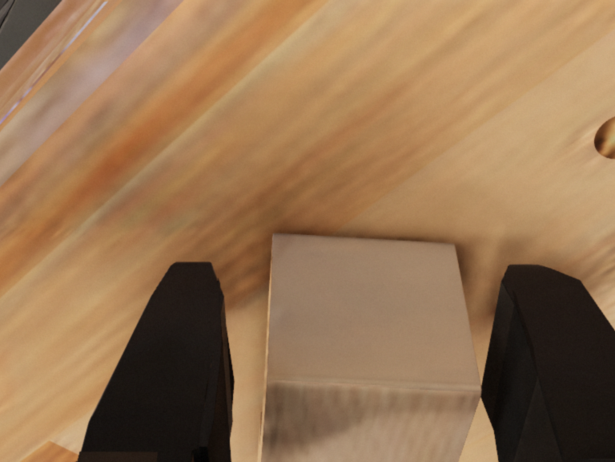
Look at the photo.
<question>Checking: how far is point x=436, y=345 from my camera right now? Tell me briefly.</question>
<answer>Roughly 12.1 cm.</answer>
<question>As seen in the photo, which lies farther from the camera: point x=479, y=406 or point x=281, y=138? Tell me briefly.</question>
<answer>It would be point x=479, y=406.</answer>
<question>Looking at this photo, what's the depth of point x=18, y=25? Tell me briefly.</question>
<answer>I'd estimate 25.0 cm.</answer>
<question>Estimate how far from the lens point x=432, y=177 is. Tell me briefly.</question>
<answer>Roughly 12.9 cm.</answer>
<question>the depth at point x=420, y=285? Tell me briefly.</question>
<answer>12.9 cm or so.</answer>
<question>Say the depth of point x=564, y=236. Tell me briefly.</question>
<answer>I'd say 13.7 cm.</answer>
